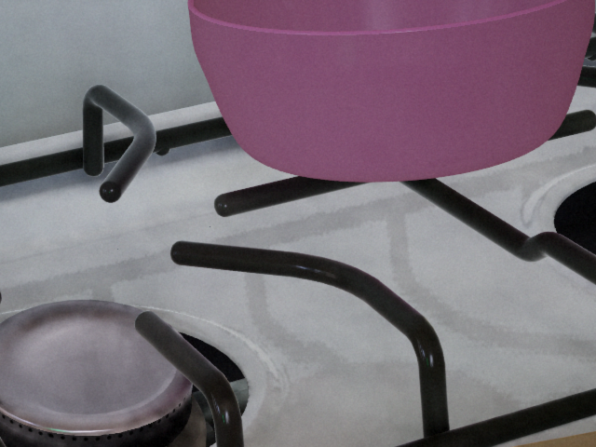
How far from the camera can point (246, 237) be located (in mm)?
754

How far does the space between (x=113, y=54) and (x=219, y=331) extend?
8.43 inches

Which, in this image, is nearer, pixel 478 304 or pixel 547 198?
pixel 478 304

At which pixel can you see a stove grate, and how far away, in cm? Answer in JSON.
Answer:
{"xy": [552, 416], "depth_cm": 58.9}

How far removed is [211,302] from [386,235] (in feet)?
0.24

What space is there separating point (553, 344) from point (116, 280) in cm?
14.1

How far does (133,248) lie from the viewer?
29.44 inches

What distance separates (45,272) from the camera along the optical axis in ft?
2.40

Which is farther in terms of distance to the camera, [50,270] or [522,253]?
[50,270]

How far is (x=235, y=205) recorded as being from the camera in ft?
2.15

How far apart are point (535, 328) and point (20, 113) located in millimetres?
255

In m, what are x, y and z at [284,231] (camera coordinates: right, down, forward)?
(-0.004, 0.003, 0.757)

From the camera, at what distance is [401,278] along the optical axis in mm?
722

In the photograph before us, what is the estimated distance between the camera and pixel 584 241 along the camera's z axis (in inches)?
34.56

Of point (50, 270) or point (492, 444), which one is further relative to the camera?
point (50, 270)

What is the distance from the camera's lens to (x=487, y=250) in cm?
74.1

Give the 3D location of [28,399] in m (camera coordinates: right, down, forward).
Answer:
(-0.073, 0.048, 0.628)

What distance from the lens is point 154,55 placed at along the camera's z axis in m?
0.88
